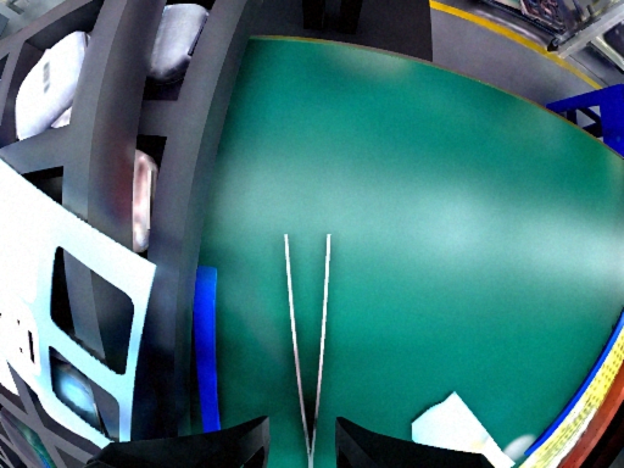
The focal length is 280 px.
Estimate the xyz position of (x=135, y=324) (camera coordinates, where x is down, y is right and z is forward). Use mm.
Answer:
(24, -47, 62)

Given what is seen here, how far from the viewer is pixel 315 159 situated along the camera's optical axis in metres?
0.107

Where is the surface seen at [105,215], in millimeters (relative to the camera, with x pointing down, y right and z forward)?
(-6, -66, 73)

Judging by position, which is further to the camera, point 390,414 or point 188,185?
point 390,414

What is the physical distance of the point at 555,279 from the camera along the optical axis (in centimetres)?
10.9

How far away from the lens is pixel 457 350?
4.38 inches

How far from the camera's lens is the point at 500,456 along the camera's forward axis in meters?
0.114

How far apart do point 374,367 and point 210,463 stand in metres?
0.087

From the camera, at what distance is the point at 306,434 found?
0.109 m

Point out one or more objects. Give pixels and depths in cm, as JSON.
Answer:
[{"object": "flat sheet", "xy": [26, 267], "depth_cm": 6.3}, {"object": "long blue strip", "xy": [204, 293], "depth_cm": 10.7}]

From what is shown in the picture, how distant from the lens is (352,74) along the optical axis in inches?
4.12

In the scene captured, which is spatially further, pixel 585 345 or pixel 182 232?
pixel 585 345

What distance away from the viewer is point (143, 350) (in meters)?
0.090

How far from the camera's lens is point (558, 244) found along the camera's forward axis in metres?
0.108

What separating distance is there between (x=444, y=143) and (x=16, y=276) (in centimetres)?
18.2

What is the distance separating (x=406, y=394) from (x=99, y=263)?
0.133 m

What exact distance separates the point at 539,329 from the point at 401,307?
0.289 feet
